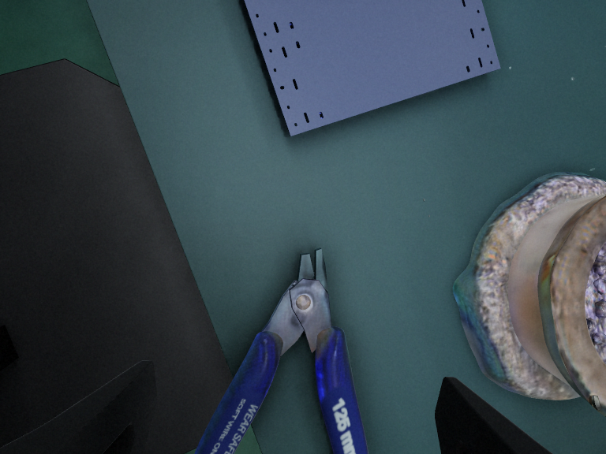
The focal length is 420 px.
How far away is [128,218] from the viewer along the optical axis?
23.91 inches

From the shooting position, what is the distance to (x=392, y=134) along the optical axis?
0.190m

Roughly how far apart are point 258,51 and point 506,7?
0.123 metres

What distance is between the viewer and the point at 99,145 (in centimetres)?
59.6

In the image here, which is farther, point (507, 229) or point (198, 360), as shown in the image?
point (198, 360)

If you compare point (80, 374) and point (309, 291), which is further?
point (80, 374)

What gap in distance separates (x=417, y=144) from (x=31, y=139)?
0.583 metres

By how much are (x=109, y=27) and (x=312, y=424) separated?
18.7 centimetres

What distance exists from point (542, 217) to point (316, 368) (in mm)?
124

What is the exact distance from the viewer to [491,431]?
0.080m

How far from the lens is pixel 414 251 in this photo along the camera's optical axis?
0.639 feet

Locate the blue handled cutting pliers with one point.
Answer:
(344, 412)

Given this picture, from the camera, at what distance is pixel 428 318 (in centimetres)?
19.7

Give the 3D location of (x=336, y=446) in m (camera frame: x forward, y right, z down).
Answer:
(0.179, 0.014, 0.095)

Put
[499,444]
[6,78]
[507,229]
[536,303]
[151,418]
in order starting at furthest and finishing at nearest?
[6,78], [507,229], [536,303], [151,418], [499,444]

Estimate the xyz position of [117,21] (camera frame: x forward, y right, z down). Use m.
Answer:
(0.164, -0.073, -0.081)

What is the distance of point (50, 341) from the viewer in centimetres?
59.2

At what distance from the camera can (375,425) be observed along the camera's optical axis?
0.636ft
